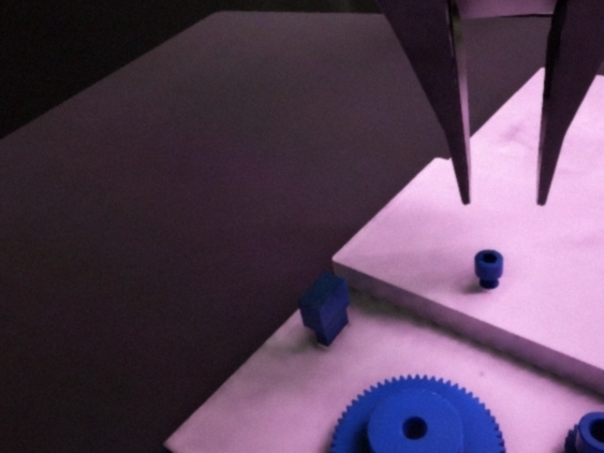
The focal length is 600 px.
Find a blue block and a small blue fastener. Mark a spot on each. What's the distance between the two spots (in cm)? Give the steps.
Blue block: pixel (314, 302), depth ≈ 25.8 cm
Small blue fastener: pixel (487, 274), depth ≈ 25.9 cm
Offset in the image plane ≈ 7.6 cm
Depth offset = 25.9 - 25.8 = 0.1 cm
Total distance = √(offset in the image plane² + depth offset²) = √(7.6² + 0.1²) = 7.6 cm
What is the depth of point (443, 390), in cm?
23.2
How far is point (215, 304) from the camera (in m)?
0.315
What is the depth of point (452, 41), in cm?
19.8
